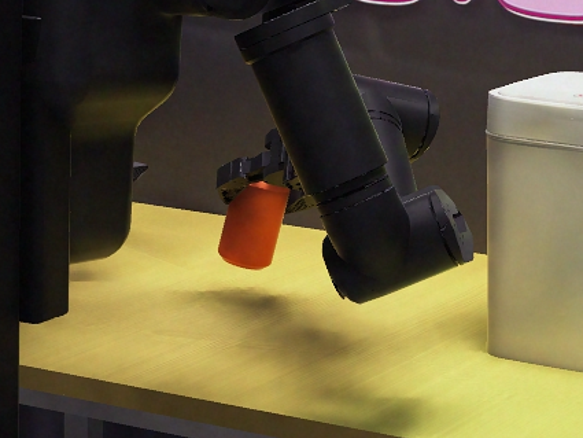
line length pixel (10,203) to the white desktop garbage bin at (561,173): 64 cm.
line length pixel (580,306) to pixel (360,345): 26 cm.
line length pixel (139,383) to pixel (217,357): 14 cm.
line length pixel (571,409) to pixel (399,225): 33 cm.
distance camera to pixel (139,383): 246 cm.
camera depth of the white desktop garbage bin at (561,173): 252 cm.
pixel (580,306) depth: 255 cm.
